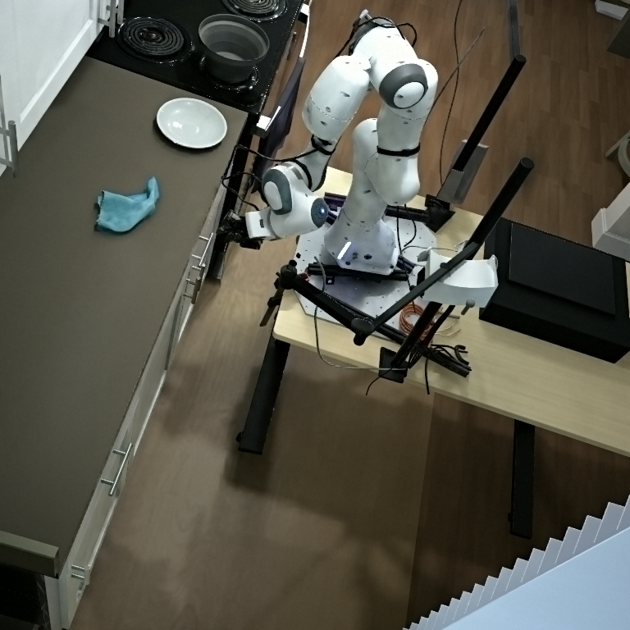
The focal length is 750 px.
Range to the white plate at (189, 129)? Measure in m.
Approximately 2.16 m.

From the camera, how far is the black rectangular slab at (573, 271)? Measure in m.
Approximately 2.26 m.

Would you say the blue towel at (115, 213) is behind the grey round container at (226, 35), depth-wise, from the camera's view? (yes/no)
No.

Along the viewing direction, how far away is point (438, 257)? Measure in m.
Approximately 1.57 m.

